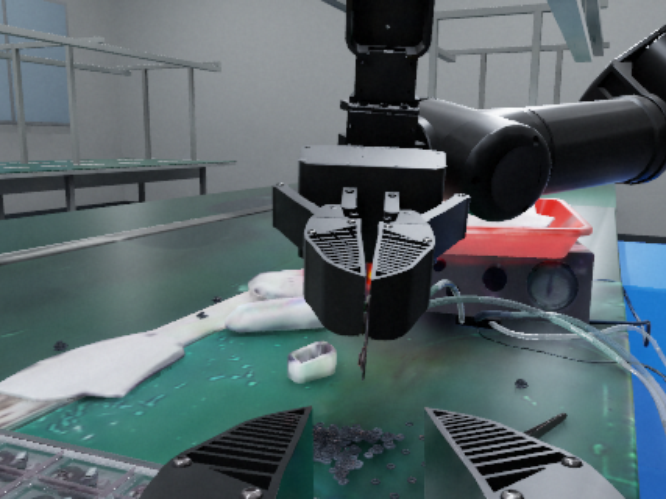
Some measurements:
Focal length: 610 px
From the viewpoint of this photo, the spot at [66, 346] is 53.8 centimeters away.
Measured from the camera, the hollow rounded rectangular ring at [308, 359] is 47.7 centimeters away.
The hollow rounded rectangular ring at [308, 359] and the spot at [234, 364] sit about 6.5 centimeters from each other.
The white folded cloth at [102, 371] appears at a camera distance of 46.0 centimeters.
